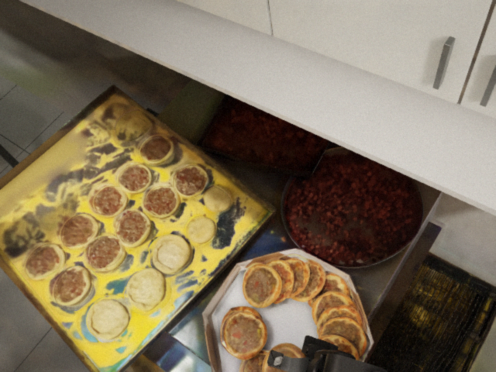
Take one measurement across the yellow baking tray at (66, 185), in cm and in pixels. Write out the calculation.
True span ≈ 60.3 cm
Edge pixels: (32, 304), (192, 144)
Span in pixels = √((192 - 32)² + (304 - 144)²) = 226 px
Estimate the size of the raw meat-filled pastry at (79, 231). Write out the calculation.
True span ≈ 10.7 cm
Edge pixels: (65, 246), (94, 217)
Span in pixels = √((94 - 65)² + (246 - 217)²) = 41 px
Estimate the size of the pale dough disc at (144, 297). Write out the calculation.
True span ≈ 11.4 cm
Edge pixels: (136, 312), (159, 271)
Span in pixels = √((159 - 136)² + (312 - 271)²) = 47 px
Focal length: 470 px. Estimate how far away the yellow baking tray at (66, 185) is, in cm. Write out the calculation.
Distance from the camera = focal length · true span / span in pixels = 470 · 60.3 / 226 = 125.4 cm
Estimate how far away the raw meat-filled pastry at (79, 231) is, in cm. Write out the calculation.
Distance from the camera = focal length · true span / span in pixels = 470 · 10.7 / 41 = 122.7 cm
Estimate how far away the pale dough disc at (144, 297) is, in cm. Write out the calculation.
Distance from the camera = focal length · true span / span in pixels = 470 · 11.4 / 47 = 114.0 cm
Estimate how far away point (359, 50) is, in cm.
87.0
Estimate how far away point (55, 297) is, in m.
1.20
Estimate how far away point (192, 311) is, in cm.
114.7
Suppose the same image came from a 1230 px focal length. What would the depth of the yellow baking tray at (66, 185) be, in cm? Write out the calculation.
Distance from the camera = focal length · true span / span in pixels = 1230 · 60.3 / 226 = 328.2 cm
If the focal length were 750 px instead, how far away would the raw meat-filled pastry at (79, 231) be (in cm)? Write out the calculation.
Distance from the camera = focal length · true span / span in pixels = 750 · 10.7 / 41 = 195.7 cm
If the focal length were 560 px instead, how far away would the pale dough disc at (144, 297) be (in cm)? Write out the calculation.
Distance from the camera = focal length · true span / span in pixels = 560 · 11.4 / 47 = 135.8 cm
